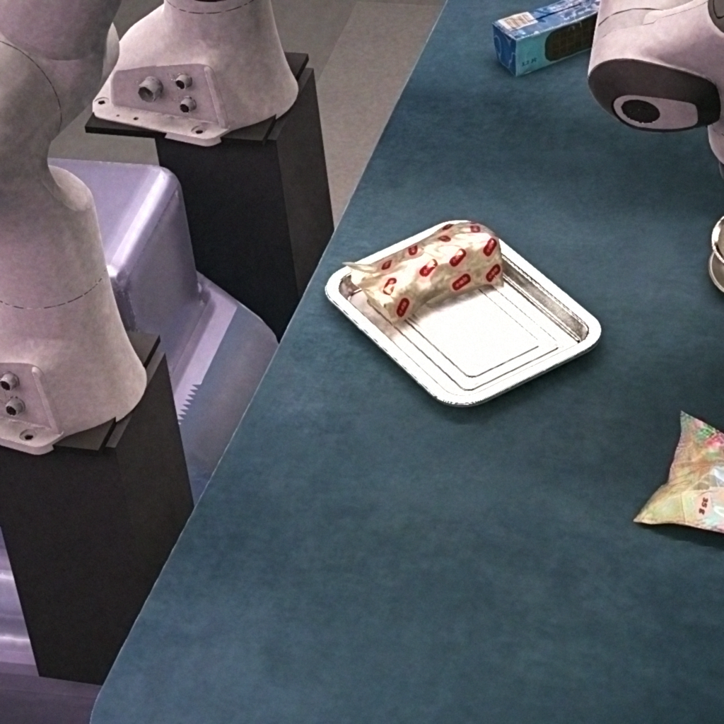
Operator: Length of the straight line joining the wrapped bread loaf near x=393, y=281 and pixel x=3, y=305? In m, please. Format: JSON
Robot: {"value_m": 0.38}
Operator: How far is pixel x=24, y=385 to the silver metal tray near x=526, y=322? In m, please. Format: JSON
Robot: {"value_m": 0.48}
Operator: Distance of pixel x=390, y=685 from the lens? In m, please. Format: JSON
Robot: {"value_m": 2.06}
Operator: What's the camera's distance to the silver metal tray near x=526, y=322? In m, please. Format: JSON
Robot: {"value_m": 2.40}
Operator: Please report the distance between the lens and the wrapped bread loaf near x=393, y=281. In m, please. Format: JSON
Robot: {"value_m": 2.40}
